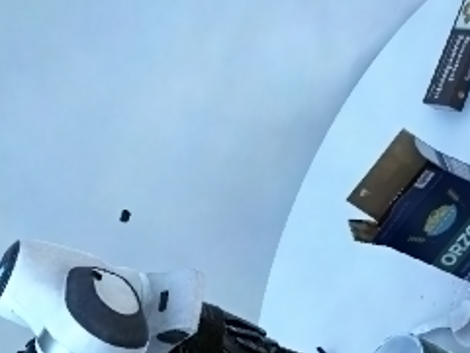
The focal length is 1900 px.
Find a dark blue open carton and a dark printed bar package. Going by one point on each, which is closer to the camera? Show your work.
Dark blue open carton: at (455, 216), depth ≈ 199.8 cm
Dark printed bar package: at (453, 97), depth ≈ 222.0 cm
Depths: 199.8 < 222.0
Answer: dark blue open carton
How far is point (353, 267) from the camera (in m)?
2.319
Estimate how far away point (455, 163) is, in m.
1.987
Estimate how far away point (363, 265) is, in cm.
230.0
